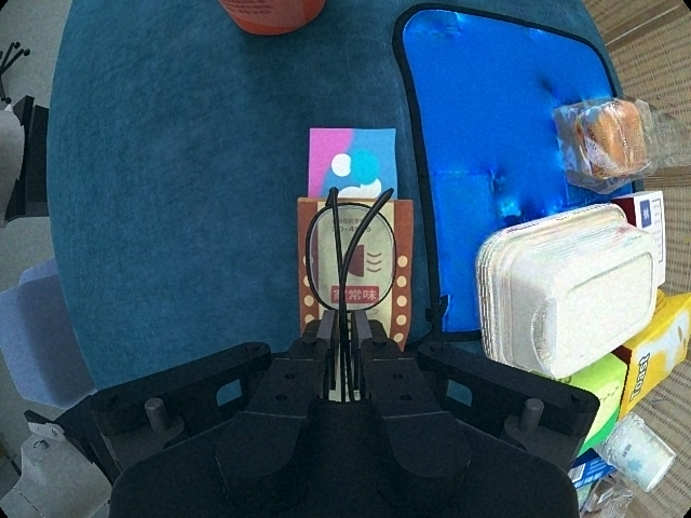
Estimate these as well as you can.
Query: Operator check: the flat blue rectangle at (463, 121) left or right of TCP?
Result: right
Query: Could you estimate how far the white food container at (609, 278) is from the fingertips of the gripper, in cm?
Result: 19.2 cm
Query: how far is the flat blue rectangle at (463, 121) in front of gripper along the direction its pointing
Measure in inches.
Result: 3.7 in
